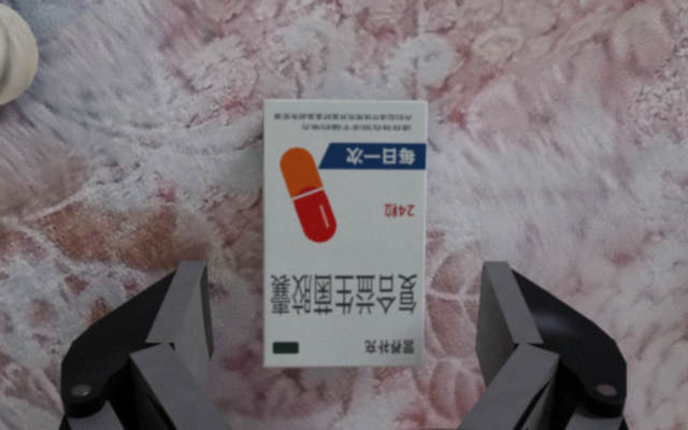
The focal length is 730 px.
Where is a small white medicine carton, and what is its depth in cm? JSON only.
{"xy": [348, 264], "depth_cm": 18.1}
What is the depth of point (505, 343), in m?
0.16
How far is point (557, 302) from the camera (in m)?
0.17
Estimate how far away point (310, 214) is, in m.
0.18
